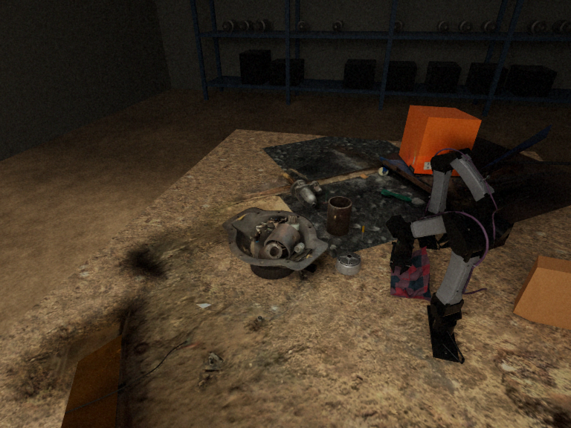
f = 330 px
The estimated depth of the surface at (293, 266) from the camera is 1.18 meters.
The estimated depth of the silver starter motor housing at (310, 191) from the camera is 1.78 meters.
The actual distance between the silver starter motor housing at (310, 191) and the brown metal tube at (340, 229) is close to 0.32 meters.
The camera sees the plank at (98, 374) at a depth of 0.99 meters.
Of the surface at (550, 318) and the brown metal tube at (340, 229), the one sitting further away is the brown metal tube at (340, 229).
